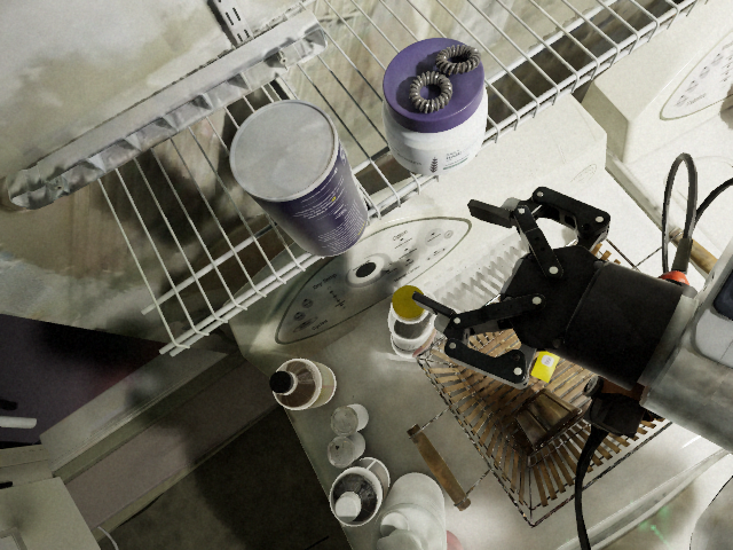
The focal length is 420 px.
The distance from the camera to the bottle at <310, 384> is 22.8 inches.
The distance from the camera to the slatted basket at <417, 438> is 21.3 inches.
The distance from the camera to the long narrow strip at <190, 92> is 18.9 inches.
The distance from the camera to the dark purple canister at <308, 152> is 12.3 inches.
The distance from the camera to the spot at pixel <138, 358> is 62.0 inches.
